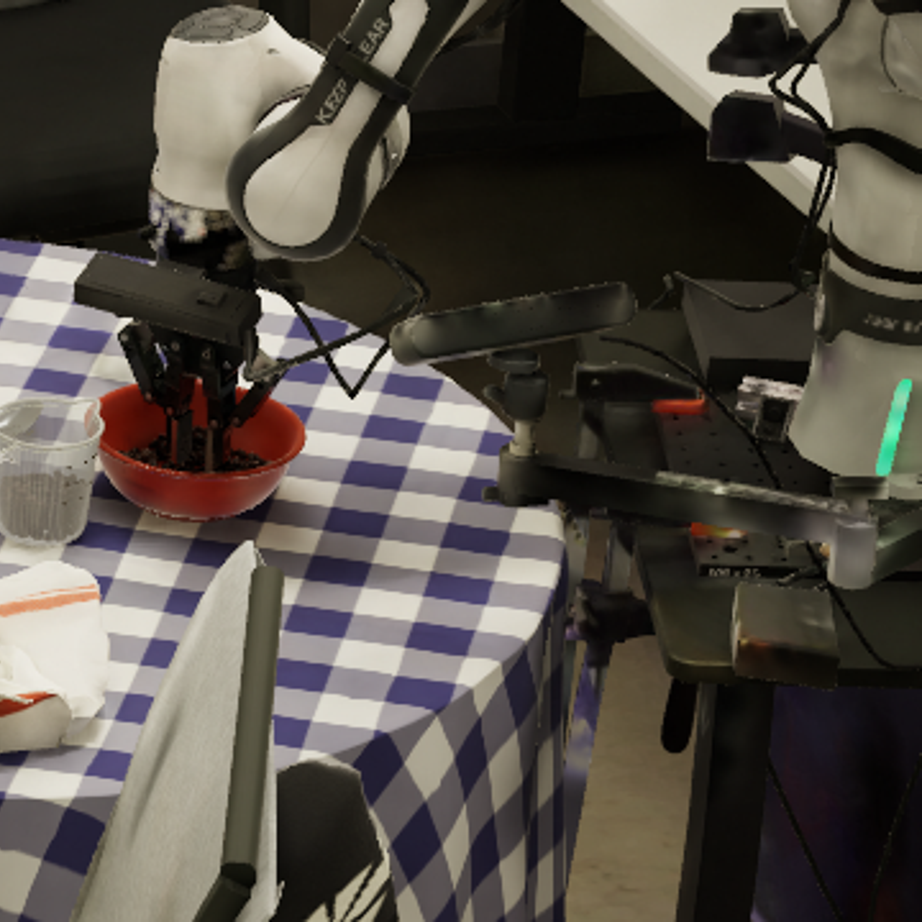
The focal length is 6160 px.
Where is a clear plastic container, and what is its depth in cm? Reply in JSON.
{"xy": [24, 467], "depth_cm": 437.9}
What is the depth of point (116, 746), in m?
4.157
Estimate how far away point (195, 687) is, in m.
3.621
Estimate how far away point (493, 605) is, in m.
4.376
